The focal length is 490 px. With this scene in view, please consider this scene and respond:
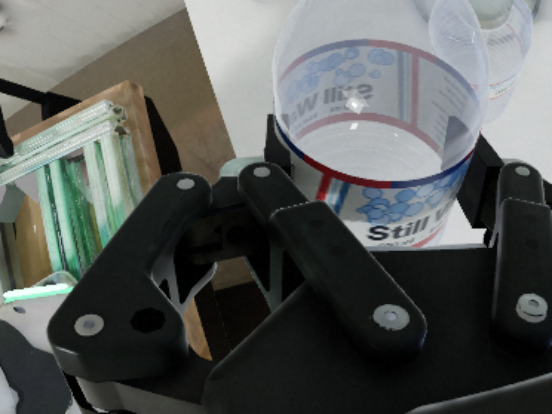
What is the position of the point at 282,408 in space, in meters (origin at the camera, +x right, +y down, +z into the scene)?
(0.001, 0.030, 0.069)

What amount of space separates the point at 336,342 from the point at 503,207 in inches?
2.01

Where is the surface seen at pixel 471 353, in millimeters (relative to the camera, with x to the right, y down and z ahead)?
(32, 25, 76)

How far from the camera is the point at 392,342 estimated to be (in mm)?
72

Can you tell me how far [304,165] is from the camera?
133mm

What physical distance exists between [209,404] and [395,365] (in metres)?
0.029

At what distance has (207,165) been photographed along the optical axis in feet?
4.238

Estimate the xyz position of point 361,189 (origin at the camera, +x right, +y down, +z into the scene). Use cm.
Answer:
(2.2, -0.4, 12.7)

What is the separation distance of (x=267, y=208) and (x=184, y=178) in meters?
0.023

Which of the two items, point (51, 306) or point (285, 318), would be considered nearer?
point (285, 318)

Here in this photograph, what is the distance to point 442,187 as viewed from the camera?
0.131 m

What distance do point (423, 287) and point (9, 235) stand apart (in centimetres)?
56.8

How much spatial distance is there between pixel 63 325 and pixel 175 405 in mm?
23

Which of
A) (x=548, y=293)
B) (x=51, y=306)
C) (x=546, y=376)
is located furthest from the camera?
(x=51, y=306)

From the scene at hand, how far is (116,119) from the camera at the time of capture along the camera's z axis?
0.483 metres

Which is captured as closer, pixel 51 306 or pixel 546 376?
pixel 546 376

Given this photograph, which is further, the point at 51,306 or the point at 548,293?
the point at 51,306

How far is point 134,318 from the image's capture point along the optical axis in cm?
8.1

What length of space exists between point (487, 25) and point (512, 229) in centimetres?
16.7

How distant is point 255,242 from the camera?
123 mm

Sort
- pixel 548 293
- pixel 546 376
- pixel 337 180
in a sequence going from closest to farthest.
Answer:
1. pixel 546 376
2. pixel 548 293
3. pixel 337 180

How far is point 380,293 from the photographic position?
80 mm

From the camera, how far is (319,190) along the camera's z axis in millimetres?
136
